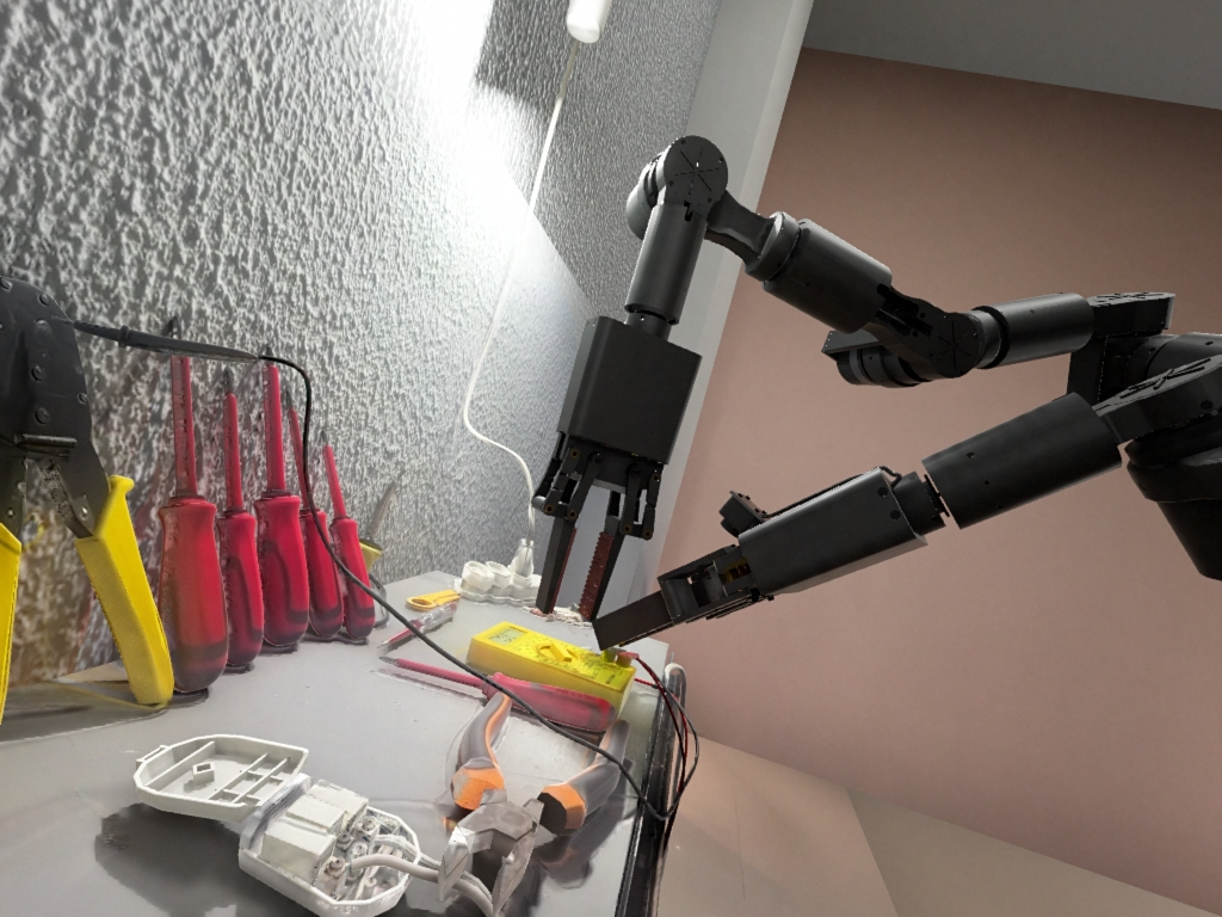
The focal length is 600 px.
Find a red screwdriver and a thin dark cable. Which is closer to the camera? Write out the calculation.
Red screwdriver: pixel (236, 549), depth ≈ 37.0 cm
Thin dark cable: pixel (419, 633), depth ≈ 31.4 cm
Comparison: 31.4 < 37.0
Closer to the camera: thin dark cable
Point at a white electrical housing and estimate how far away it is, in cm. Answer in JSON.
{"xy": [201, 776], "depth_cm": 23.2}
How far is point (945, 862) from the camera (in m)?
1.78
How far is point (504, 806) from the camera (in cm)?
25.9
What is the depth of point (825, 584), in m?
2.18
